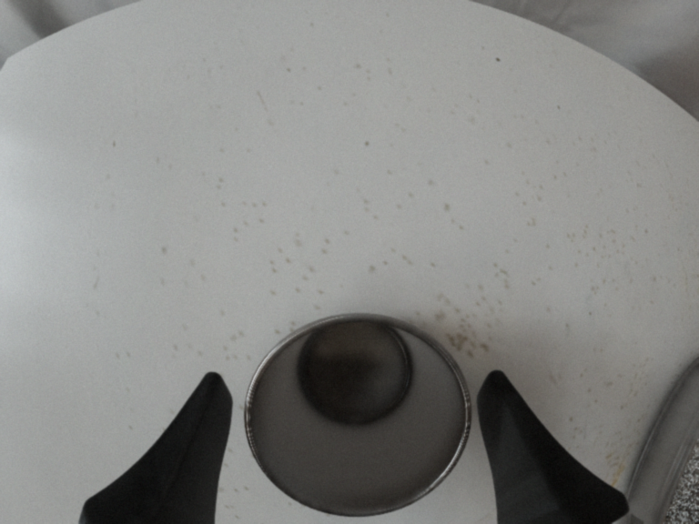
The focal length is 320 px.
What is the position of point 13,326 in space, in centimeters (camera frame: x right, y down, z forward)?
(-30.5, 5.8, 16.4)

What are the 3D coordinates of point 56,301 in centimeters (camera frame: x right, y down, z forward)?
(-22.5, 3.0, 16.7)

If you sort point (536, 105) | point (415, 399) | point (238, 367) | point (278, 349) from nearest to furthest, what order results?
point (278, 349)
point (415, 399)
point (238, 367)
point (536, 105)

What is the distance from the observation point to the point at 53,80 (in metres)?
0.196

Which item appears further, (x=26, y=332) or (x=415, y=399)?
(x=26, y=332)

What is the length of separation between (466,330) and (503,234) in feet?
0.201

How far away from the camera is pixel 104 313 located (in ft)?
0.547

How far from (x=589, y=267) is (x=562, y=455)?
15.1cm

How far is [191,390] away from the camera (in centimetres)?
16.1

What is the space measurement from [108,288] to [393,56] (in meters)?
0.252

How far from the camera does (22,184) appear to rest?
0.180 meters

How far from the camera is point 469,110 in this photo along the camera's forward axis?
0.182m

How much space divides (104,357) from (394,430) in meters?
0.191

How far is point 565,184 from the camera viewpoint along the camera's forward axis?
0.579ft

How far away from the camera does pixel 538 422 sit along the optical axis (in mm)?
80

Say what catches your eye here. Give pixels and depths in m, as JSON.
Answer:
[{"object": "metal beaker", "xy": [341, 438], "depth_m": 0.138}]

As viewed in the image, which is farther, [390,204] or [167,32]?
[167,32]

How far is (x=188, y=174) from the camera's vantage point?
0.177m
